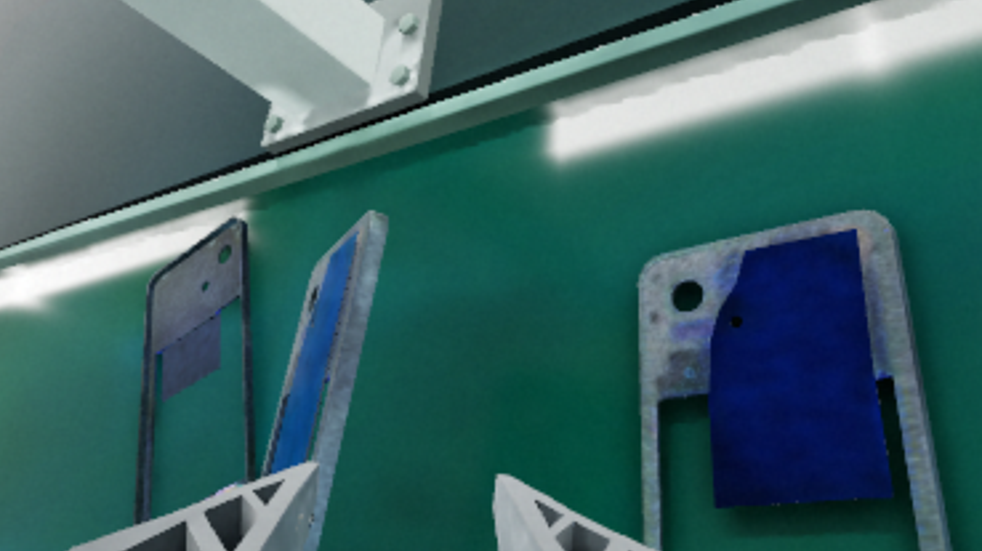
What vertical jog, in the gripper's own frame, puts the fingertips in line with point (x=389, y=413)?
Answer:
Down 9.4cm
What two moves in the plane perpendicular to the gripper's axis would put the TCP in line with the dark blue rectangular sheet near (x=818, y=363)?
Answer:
Right 10.9cm / down 3.6cm
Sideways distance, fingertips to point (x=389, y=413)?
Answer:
Left 1.1cm
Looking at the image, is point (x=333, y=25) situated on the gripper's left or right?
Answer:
Left
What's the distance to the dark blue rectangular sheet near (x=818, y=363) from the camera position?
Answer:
Around 25.0cm
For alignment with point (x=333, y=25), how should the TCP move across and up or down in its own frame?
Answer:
Left 3.9cm / up 5.2cm
